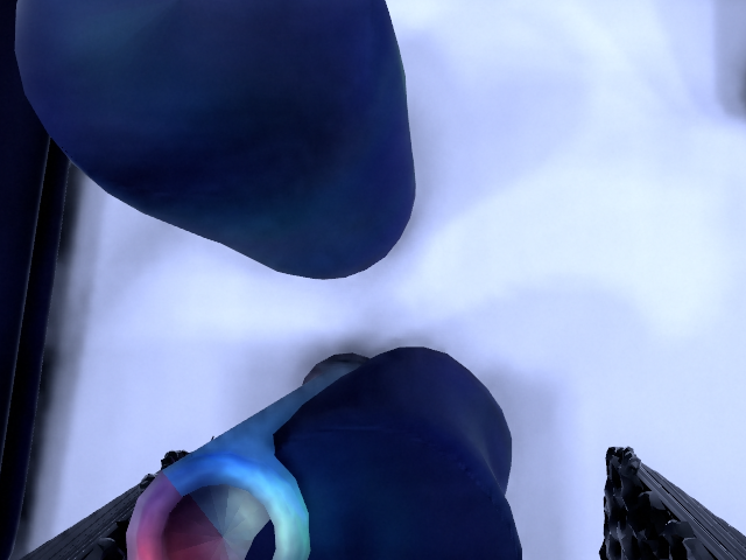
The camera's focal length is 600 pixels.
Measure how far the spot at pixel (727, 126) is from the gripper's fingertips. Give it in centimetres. Approximately 13.6 centimetres
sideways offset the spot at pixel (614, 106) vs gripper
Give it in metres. 0.056 metres to the right
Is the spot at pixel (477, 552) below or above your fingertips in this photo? Below
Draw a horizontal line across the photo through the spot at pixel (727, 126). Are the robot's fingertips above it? No
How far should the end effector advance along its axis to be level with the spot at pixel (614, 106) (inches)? Approximately 3.9 inches
